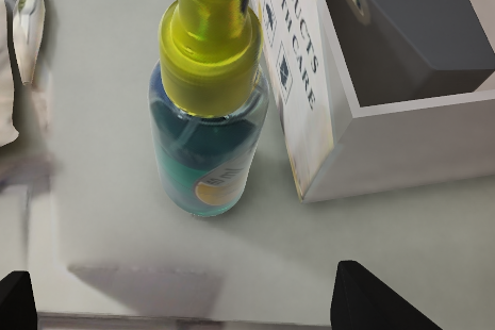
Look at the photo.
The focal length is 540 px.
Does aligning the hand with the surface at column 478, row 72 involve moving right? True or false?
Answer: true
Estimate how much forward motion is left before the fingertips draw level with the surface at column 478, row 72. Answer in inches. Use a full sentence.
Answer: Looking down the gripper's axis, the fingertips are behind the surface at column 478, row 72 by 3.8 inches.
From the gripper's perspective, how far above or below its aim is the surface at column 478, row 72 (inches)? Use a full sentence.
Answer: To bring the jaws onto the surface at column 478, row 72 vertically in the wrist view, the gripper should travel 0.1 inches up.
